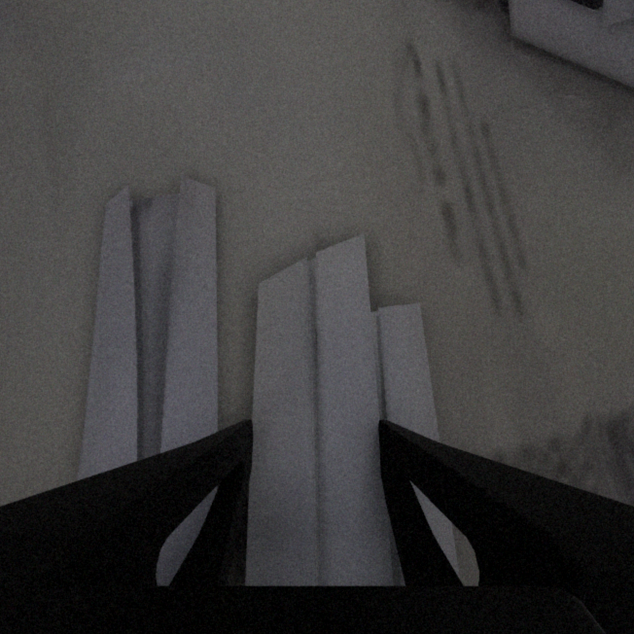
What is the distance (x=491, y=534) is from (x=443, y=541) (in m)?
0.084

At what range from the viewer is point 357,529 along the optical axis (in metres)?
0.096

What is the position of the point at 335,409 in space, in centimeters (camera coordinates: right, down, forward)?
(0.7, 3.3, 10.6)

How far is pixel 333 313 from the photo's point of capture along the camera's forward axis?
11.6cm

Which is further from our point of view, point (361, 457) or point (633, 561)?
point (361, 457)

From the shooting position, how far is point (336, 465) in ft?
0.332

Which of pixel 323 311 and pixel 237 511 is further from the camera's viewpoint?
pixel 323 311

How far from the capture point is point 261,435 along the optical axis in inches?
4.17

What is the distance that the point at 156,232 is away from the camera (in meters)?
0.130

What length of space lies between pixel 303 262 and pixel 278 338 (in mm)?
32

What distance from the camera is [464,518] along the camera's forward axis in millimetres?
49

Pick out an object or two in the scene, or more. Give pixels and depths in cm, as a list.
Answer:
- folded paper strip (327, 343): 11.3 cm

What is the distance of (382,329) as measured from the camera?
0.409 ft

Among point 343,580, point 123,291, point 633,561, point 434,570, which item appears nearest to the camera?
point 633,561

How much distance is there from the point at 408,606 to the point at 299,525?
83 mm

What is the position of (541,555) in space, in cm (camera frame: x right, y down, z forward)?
(2.6, 2.7, 3.4)

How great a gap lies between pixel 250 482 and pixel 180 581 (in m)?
0.034

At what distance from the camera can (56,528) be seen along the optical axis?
3.3cm
